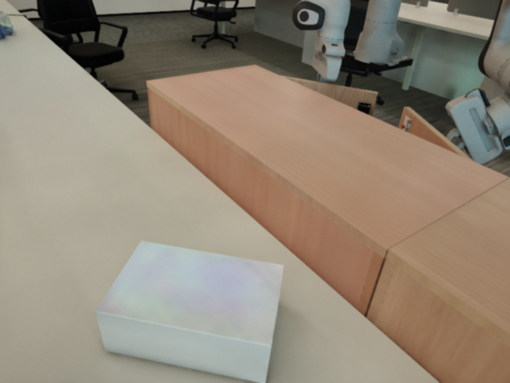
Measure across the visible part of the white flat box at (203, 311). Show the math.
Real span ≈ 24.8 cm
Edge pixels: (105, 295), (274, 324)
Span in the image = √((274 - 105)² + (324 - 295)²) = 171 px
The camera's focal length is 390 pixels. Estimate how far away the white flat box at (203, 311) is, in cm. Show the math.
Distance = focal length × real span / span in the image = 390 × 24.8 / 171 = 56.6 cm
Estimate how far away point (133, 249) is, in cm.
78.0
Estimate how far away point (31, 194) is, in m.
0.91
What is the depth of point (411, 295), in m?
0.59
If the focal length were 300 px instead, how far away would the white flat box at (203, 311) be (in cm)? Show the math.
Distance = focal length × real span / span in the image = 300 × 24.8 / 171 = 43.5 cm
